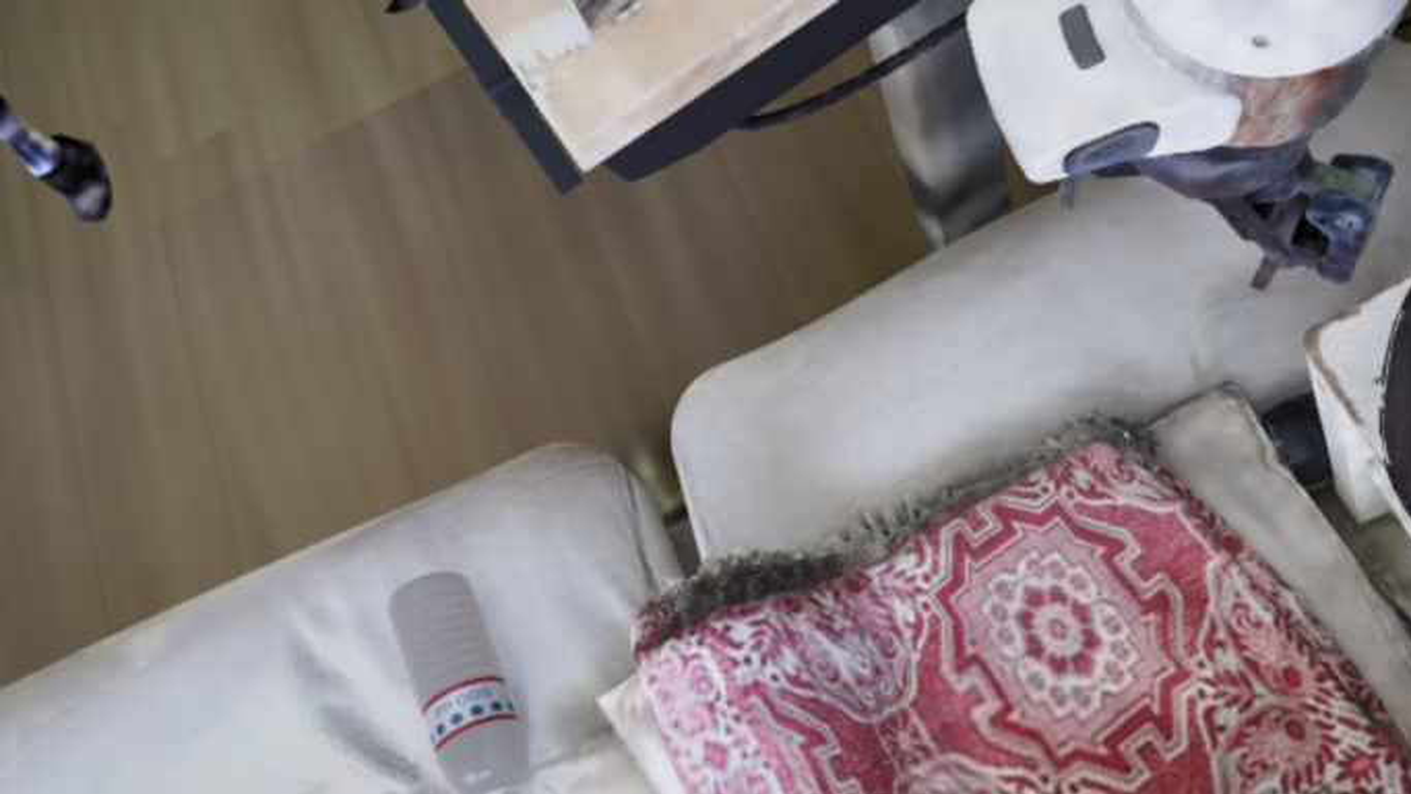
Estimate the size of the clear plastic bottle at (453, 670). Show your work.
True size ≈ 17.4 cm
Opposite edges: (419, 577), (496, 789)
Apparent size = √((496 − 419)² + (789 − 577)²) = 226 px
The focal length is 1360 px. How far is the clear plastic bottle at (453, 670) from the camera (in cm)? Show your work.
Depth = focal length × true size ÷ apparent size = 1360 × 17.4 ÷ 226 = 104.7 cm
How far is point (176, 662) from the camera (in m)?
1.116
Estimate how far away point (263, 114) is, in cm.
197.7
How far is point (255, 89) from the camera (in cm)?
199.9
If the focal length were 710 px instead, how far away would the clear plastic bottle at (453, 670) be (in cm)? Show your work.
Depth = focal length × true size ÷ apparent size = 710 × 17.4 ÷ 226 = 54.7 cm
